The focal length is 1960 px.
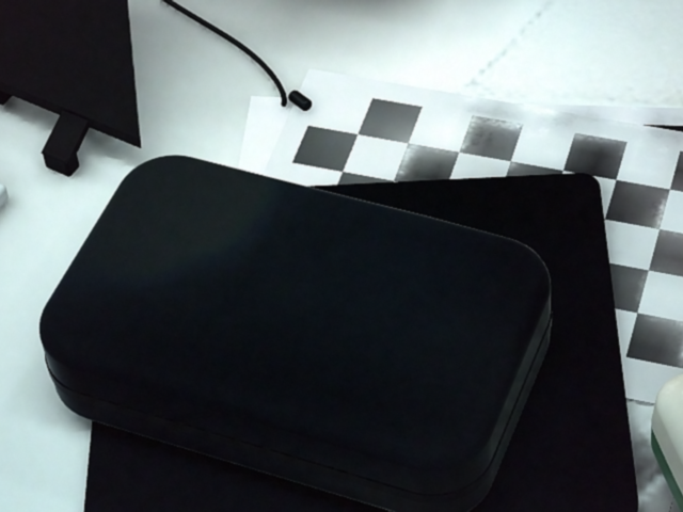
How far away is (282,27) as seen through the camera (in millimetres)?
1313

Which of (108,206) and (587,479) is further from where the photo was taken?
(108,206)

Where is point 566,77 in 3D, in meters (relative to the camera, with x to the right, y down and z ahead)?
(0.145, -0.116, 1.266)

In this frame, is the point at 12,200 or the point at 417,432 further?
the point at 12,200

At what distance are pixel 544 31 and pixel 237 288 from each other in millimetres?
334

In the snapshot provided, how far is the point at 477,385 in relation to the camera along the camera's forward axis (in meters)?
1.027

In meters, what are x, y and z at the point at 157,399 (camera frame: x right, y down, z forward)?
(-0.099, 0.077, 1.052)

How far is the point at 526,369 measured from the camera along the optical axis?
1.063m

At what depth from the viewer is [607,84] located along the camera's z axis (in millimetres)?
1259

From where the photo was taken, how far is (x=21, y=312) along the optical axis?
1165 millimetres

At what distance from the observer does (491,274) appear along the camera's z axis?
1073mm

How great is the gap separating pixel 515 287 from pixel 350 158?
19.9 centimetres

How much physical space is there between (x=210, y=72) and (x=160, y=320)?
272 millimetres

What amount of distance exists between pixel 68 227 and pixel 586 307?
0.322 m

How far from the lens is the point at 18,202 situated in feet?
4.012

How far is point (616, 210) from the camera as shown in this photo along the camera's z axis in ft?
3.884

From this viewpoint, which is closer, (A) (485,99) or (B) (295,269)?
(B) (295,269)

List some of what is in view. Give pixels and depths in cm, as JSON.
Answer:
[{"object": "black case", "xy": [263, 366], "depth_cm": 104.2}, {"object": "chequered sheet", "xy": [661, 117], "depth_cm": 123.4}]
